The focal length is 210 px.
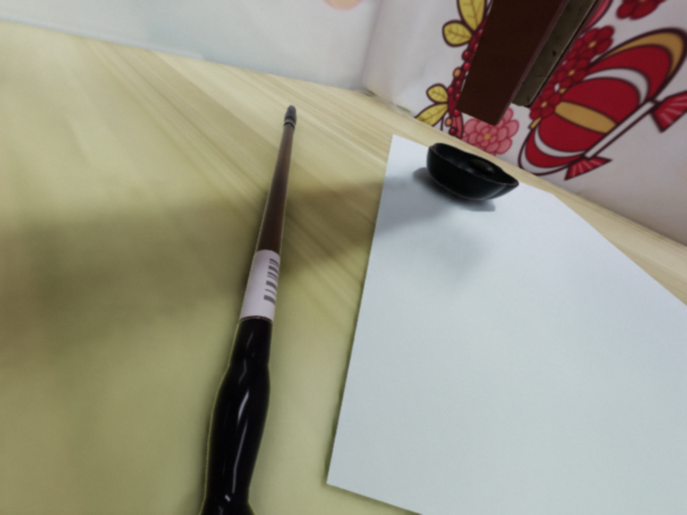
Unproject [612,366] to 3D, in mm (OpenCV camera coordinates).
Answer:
(100, 41, 77)

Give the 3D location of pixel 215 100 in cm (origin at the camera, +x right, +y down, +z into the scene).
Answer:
(-10.7, -13.1, 17.4)

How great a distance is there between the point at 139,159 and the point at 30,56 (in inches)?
6.05

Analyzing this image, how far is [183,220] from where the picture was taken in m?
0.075

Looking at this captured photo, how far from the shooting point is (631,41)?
0.234 metres

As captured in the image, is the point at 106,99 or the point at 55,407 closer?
the point at 55,407

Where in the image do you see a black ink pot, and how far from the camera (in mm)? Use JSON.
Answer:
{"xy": [469, 184], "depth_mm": 139}

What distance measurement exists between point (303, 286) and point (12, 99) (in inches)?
6.72

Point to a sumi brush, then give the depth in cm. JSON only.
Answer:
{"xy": [242, 372], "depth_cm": 4.0}

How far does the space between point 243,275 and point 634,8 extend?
0.477 m

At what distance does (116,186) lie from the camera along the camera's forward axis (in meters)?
0.078

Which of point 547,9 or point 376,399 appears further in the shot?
point 547,9

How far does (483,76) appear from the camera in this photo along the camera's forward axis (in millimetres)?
95

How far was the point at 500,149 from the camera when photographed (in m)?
0.339

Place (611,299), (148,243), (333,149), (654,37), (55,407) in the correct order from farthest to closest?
(654,37) → (333,149) → (611,299) → (148,243) → (55,407)

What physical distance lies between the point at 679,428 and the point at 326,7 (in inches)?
21.04

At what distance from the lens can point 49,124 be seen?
9.3cm

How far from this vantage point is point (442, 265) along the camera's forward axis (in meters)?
0.093

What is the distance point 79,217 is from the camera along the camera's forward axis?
6.5 cm
